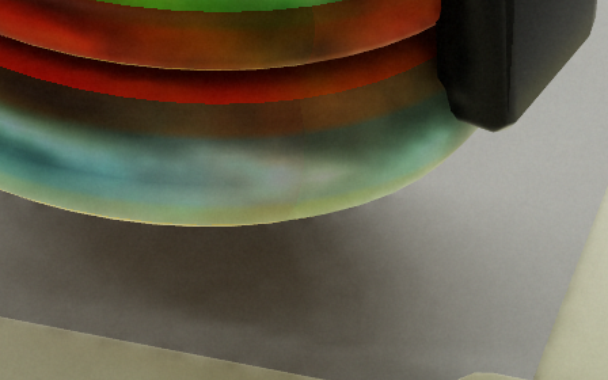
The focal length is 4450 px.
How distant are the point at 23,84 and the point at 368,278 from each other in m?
0.060

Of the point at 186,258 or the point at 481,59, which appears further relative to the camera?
the point at 186,258

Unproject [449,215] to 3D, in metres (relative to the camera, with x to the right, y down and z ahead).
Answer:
(0.016, 0.003, 0.497)

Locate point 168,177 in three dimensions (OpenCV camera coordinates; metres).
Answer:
(-0.013, -0.001, 0.439)

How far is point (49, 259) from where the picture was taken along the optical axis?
483 mm

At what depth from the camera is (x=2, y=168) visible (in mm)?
444

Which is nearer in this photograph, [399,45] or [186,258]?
[399,45]

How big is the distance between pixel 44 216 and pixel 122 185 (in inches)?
2.03

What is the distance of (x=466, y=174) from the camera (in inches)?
19.89

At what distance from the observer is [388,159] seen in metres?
0.446

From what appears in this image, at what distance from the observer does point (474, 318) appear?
47.9cm

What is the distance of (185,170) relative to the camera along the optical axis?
0.439 m

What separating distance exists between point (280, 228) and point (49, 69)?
5.9cm

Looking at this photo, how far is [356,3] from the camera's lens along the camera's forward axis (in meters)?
0.436

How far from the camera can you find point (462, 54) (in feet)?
1.461

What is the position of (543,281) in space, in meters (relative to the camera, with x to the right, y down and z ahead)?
(0.026, 0.010, 0.486)

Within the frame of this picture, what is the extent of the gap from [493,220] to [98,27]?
79mm

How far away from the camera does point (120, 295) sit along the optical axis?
47.8 centimetres

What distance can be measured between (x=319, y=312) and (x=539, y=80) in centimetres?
4.1

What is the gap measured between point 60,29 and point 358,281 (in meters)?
0.064
